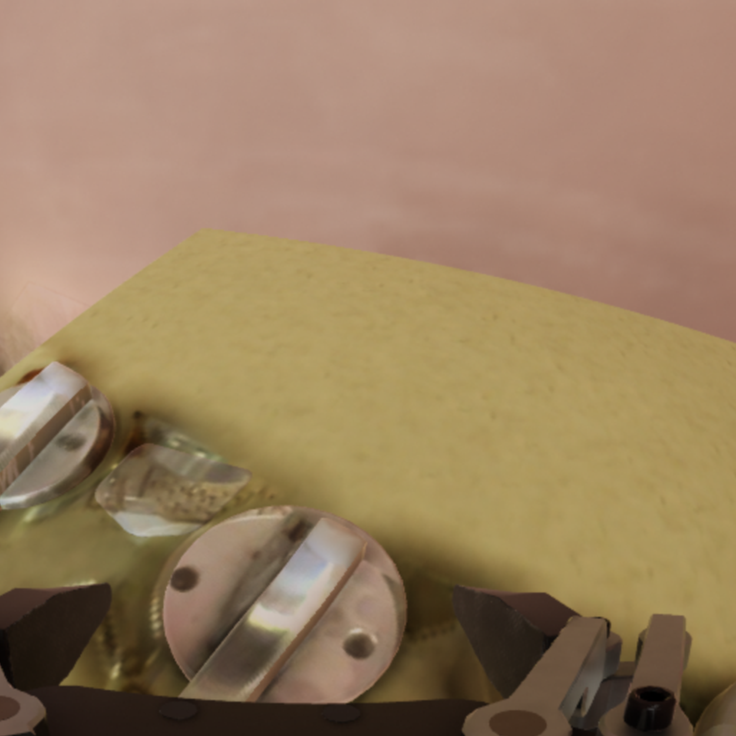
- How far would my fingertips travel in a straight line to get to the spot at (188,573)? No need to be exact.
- approximately 4 centimetres
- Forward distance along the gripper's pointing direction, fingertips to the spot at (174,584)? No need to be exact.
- approximately 2 centimetres
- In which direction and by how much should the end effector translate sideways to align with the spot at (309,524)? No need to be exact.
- right by 1 centimetre
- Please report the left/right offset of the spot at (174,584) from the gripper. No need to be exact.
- left by 4 centimetres
